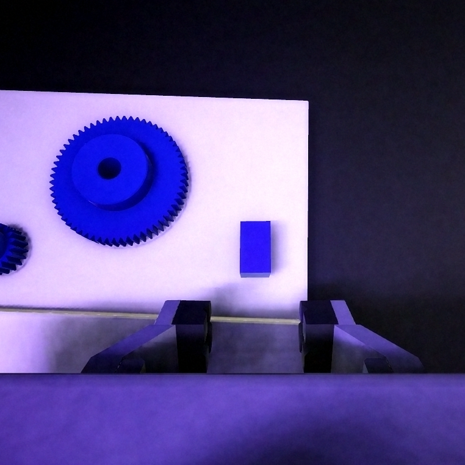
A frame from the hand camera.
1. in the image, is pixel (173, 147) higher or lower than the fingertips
higher
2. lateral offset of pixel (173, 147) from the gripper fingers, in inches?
left: 1.5
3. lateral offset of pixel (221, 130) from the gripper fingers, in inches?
left: 0.7
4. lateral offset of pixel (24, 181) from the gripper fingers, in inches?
left: 4.4
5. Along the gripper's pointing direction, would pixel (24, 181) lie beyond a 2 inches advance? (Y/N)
Y
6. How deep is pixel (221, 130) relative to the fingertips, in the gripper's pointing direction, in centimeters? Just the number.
8.3
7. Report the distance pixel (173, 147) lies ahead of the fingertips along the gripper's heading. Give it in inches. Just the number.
2.7
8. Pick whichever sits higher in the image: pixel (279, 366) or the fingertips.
the fingertips
